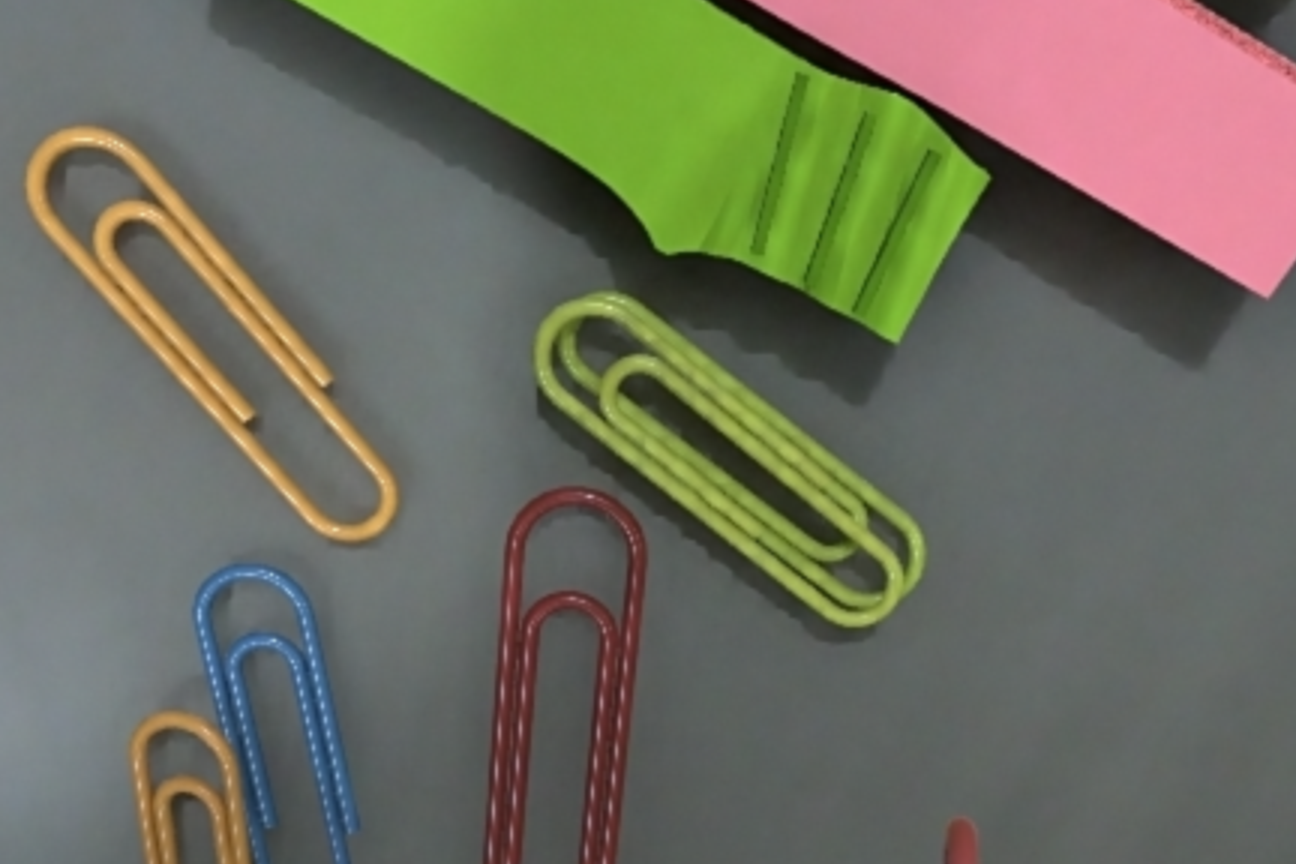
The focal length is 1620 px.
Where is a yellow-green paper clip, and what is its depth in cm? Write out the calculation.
Position in the image: (616, 418)
Edges: (546, 319), (896, 605)
Size in the image = √((896 − 546)² + (605 − 319)²) = 452 px
Real size ≈ 3.3 cm
Distance from the camera = focal length × real size / size in the image = 1620 × 3.3 / 452 = 11.8 cm
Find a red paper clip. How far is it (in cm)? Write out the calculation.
Position in the image: (634, 595)
Edges: (489, 764), (623, 775)
Size in the image = √((623 − 489)² + (775 − 764)²) = 134 px
Real size ≈ 1.0 cm
Distance from the camera = focal length × real size / size in the image = 1620 × 1.0 / 134 = 12.1 cm
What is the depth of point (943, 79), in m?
0.104
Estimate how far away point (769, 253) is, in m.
0.106
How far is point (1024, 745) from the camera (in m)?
0.134
